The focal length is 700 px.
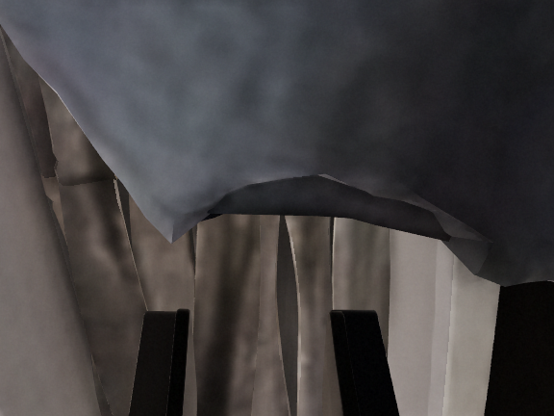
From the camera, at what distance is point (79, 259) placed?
6.23 inches

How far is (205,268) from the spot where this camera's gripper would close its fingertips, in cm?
5.0

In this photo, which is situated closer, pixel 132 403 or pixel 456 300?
pixel 132 403

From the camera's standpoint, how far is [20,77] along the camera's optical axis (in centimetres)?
13.9

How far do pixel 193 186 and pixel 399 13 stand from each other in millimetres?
33

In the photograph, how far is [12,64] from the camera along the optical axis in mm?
138

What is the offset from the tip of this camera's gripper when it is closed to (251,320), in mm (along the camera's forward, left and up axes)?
(57, 4, -4)

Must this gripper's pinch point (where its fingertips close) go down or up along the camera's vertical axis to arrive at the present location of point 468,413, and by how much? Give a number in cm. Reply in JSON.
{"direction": "down", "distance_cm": 1.8}

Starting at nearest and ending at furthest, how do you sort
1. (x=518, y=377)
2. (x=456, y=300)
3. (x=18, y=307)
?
(x=456, y=300) < (x=18, y=307) < (x=518, y=377)

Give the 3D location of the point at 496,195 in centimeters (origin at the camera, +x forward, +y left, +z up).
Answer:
(9.8, -3.0, 0.2)

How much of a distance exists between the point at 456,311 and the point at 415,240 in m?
0.020

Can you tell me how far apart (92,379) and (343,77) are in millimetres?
136

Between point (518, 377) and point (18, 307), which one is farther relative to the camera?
point (518, 377)

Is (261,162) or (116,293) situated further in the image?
(116,293)

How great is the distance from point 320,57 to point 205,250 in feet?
0.267

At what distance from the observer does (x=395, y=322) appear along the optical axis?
0.555 ft

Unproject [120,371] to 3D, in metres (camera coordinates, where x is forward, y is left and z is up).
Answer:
(0.178, 0.040, -0.042)

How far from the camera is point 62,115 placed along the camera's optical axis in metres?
0.137

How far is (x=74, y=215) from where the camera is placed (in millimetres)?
152

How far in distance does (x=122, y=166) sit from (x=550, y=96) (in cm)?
5.6

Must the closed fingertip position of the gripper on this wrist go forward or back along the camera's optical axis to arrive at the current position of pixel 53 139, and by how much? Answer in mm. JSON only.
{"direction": "forward", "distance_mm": 30}

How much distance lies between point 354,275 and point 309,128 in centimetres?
8.1

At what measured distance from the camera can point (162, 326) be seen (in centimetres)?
10.1

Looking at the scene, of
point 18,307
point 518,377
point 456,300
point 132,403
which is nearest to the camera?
point 132,403

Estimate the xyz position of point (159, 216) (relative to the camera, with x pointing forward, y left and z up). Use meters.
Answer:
(0.095, 0.016, -0.001)

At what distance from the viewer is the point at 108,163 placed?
9.4 cm

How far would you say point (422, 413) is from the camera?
158 millimetres
